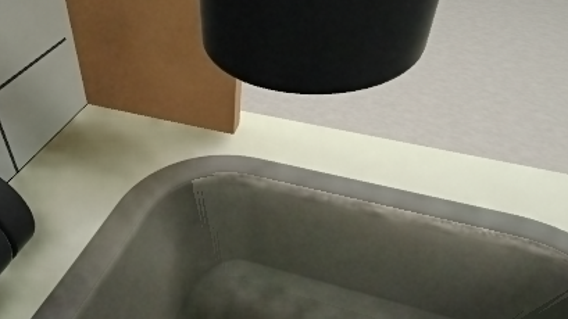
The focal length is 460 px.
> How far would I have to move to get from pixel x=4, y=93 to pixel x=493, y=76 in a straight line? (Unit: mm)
1799 mm
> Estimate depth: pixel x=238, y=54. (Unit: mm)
47 mm
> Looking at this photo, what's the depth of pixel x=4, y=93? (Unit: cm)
15.9 cm
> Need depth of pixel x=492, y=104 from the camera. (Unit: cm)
160.5 cm
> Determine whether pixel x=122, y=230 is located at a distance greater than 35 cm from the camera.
no
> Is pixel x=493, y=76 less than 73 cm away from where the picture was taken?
no
